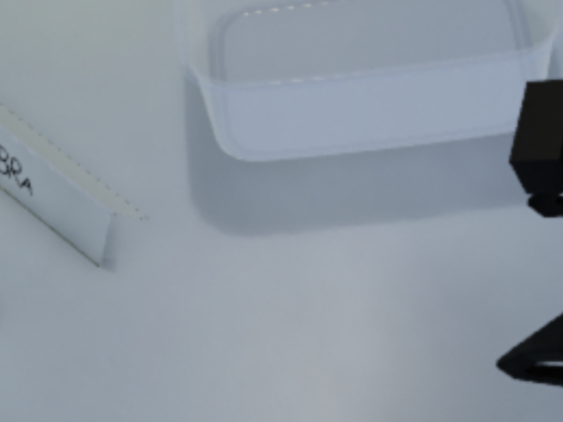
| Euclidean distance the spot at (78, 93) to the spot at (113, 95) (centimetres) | 2.4 |
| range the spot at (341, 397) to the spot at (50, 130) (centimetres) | 27.8 |
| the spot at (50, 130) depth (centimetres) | 105.5 |
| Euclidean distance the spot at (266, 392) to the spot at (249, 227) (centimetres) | 11.7 |
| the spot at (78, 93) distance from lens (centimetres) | 106.9 |
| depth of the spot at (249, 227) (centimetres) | 100.1 |
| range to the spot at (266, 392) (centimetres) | 93.8 |
